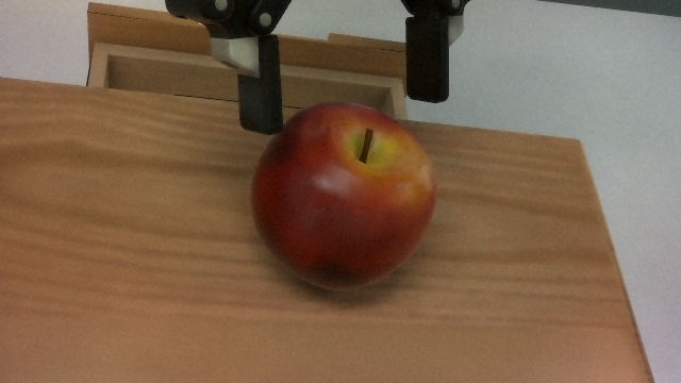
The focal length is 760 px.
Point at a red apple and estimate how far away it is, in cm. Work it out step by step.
Location: (321, 216)
Opposite edges: (291, 272), (393, 119)
Apparent size = sqrt((393 - 291)**2 + (272 - 119)**2) = 184 px
Physical size ~ 8.1 cm
Depth = focal length * physical size / apparent size = 760 * 8.1 / 184 = 33.5 cm
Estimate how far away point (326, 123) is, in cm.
32.1
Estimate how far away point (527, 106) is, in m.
0.961
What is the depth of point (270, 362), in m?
0.335
